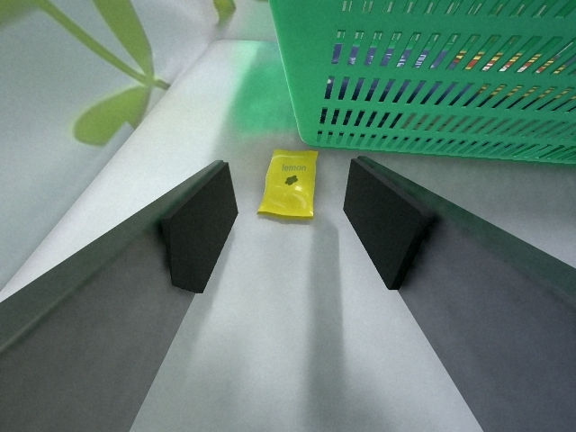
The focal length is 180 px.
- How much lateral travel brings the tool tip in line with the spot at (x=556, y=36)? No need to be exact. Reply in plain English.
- Something like 10 centimeters right.
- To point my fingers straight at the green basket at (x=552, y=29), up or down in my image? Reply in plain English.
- It's up.
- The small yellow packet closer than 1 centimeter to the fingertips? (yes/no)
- No
